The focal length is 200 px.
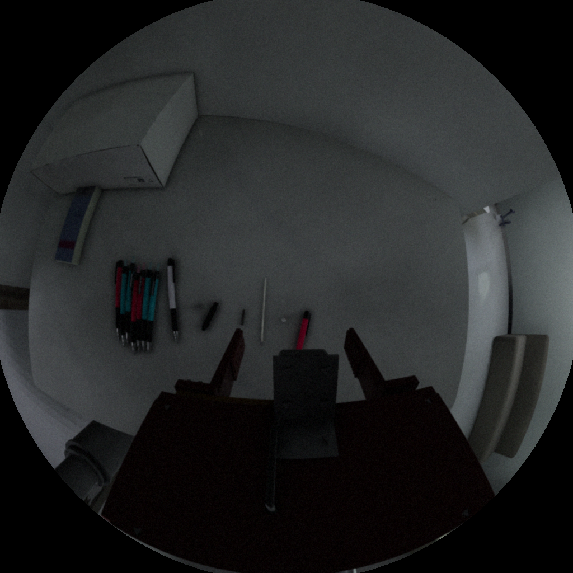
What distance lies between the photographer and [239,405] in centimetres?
8.9

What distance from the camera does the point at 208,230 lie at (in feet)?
1.010

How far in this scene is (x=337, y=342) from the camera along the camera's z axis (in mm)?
339

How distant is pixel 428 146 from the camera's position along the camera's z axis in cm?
32.1

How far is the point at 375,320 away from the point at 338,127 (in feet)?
1.393

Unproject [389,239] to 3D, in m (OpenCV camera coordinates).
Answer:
(0.219, -0.099, 0.387)

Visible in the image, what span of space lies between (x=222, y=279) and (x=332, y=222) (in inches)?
8.68

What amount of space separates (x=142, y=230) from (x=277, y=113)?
1.183 ft

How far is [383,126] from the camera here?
0.313m

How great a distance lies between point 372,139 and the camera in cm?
36.3

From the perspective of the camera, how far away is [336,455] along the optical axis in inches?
2.44

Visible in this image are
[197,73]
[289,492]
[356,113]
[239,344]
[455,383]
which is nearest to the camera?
[289,492]

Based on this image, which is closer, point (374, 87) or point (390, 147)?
point (374, 87)

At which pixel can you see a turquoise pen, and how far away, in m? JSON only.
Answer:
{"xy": [145, 299], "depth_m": 0.266}

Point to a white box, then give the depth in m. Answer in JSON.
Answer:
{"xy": [119, 145], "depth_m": 0.166}

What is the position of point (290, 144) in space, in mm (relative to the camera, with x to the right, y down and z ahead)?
(8, -300, 357)

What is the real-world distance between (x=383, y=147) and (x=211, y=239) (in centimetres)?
45.0

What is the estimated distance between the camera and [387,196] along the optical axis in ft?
1.312

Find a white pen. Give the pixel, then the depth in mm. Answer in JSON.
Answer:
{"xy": [171, 294], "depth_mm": 277}

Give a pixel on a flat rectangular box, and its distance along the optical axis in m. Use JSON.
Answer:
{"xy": [75, 222], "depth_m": 0.225}
